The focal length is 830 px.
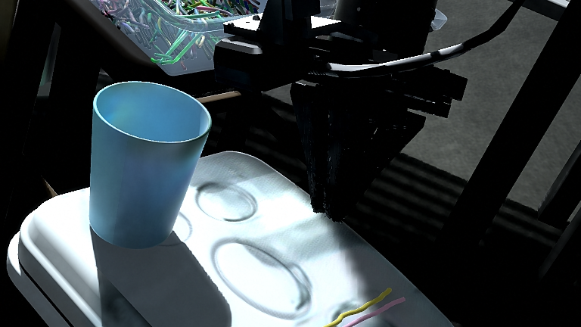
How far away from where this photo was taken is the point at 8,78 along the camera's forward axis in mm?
824

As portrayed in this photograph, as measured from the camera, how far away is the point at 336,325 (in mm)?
527

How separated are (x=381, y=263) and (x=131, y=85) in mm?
216

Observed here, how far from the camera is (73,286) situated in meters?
0.514

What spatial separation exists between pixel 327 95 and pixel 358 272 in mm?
148

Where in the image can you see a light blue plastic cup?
[150,136]

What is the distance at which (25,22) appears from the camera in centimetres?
78.8

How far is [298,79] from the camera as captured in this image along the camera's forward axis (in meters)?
0.447

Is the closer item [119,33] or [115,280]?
[115,280]

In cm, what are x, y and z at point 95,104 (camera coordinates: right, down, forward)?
(-11.7, -3.6, 50.0)

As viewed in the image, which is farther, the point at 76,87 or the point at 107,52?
the point at 76,87

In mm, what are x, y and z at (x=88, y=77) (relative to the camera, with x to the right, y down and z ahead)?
(-268, -114, 1100)

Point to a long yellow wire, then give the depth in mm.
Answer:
(358, 309), 538 mm

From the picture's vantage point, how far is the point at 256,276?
546 millimetres

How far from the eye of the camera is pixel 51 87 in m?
1.112

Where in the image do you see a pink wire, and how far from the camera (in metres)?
(402, 300), 0.560 metres

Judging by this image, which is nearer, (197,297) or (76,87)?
(197,297)

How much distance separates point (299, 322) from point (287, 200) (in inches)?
5.16

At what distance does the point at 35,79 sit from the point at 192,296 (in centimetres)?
40.7

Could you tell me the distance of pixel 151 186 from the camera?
0.503 m
